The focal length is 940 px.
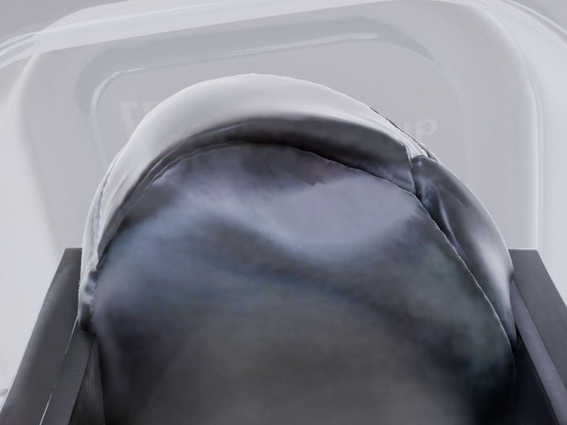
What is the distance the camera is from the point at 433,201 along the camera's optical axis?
0.321 feet

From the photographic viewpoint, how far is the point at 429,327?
0.090 meters

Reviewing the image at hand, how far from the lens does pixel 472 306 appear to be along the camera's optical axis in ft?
0.302

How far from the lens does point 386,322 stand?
3.53 inches

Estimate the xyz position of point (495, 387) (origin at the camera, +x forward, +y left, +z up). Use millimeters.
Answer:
(95, -21, -18)

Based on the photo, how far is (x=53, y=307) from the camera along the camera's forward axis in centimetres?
10.0

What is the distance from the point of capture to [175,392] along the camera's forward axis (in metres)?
0.098

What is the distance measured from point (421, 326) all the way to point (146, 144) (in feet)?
0.111

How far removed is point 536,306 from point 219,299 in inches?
1.38

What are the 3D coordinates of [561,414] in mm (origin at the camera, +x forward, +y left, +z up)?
(86, -25, -18)

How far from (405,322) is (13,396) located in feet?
0.124

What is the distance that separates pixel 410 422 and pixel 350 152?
28 millimetres

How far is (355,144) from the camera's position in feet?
0.318

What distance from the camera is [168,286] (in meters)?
0.092

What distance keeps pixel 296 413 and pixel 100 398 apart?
21mm

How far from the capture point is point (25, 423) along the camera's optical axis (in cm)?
8.3

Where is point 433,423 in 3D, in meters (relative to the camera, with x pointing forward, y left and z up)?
(0.095, -0.015, -0.021)

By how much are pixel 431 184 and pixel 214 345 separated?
0.028 meters
